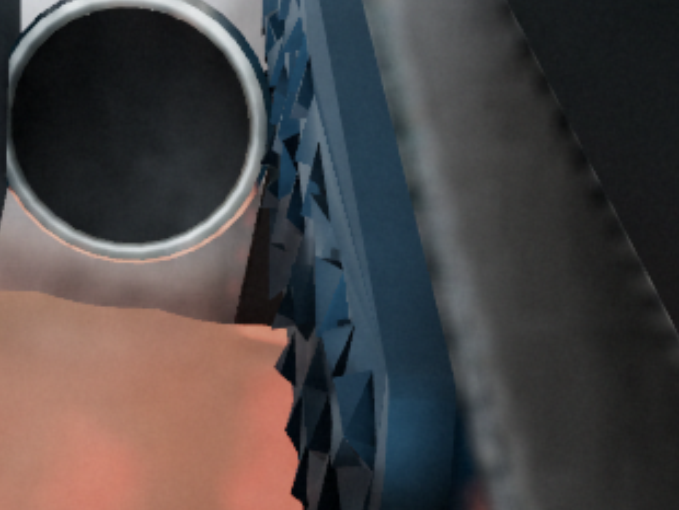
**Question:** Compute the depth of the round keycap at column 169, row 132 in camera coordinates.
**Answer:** 89 mm

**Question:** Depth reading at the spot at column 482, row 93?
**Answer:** 62 mm

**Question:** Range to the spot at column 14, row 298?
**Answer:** 149 mm

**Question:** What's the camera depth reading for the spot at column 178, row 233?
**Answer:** 90 mm

